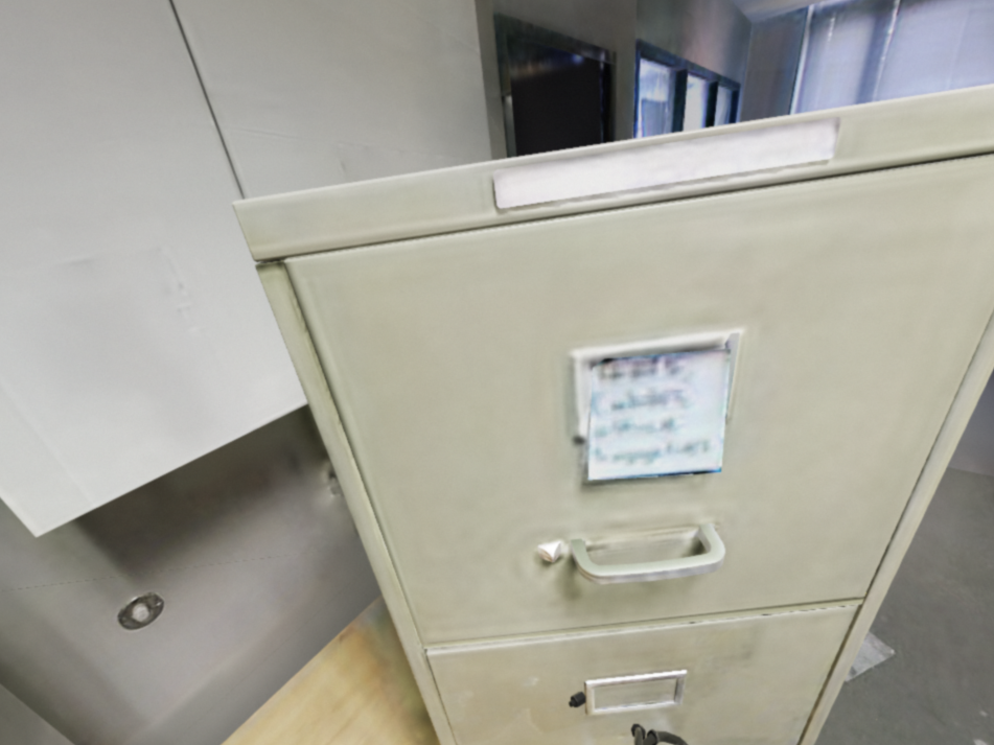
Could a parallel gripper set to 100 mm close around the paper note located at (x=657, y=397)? Yes.
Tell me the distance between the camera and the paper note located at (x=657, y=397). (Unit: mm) 217
